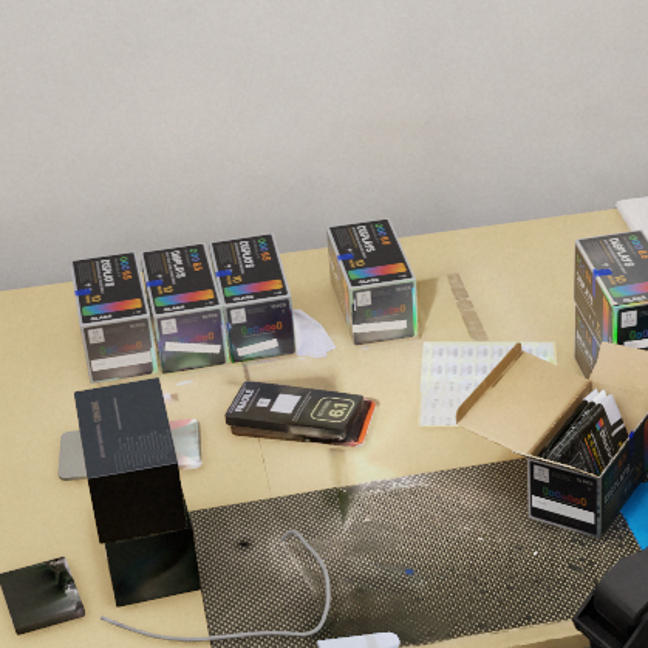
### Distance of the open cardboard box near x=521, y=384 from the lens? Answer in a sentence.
I'd say 2.31 metres.

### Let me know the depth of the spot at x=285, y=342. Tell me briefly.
Approximately 2.59 metres.

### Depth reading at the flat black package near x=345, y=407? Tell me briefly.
Maybe 2.44 metres.

